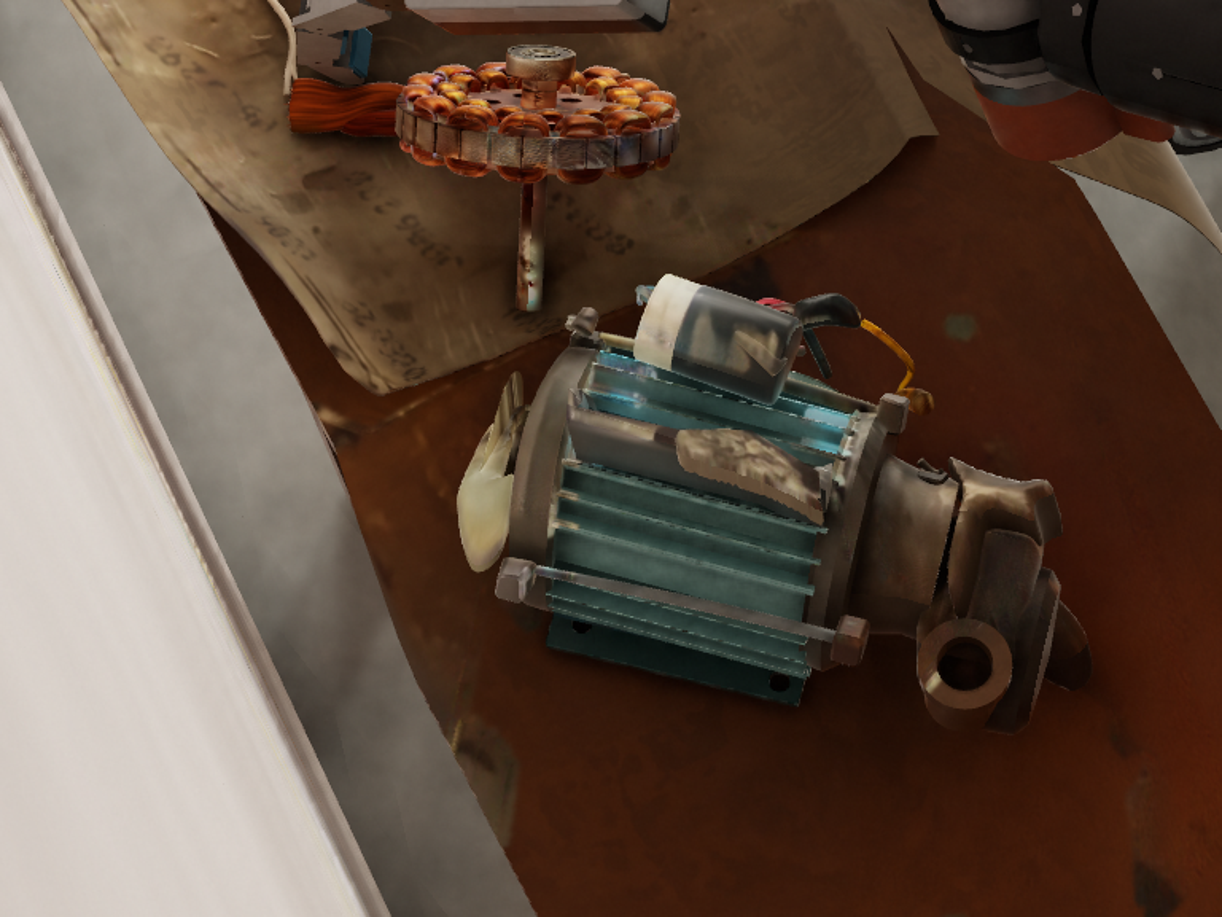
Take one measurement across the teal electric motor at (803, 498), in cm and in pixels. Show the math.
Physical size ≈ 25.4 cm
Edge pixels: (475, 449), (1058, 536)
Size in the image = √((1058 − 475)² + (536 − 449)²) = 589 px
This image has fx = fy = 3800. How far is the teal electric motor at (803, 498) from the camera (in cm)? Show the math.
Distance = focal length × physical size ÷ size in the image = 3800 × 25.4 ÷ 589 = 163.9 cm
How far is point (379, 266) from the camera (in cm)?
179.2
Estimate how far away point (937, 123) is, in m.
1.807
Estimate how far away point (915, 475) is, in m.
1.640
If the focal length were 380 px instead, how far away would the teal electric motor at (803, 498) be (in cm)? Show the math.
Distance = focal length × physical size ÷ size in the image = 380 × 25.4 ÷ 589 = 16.4 cm
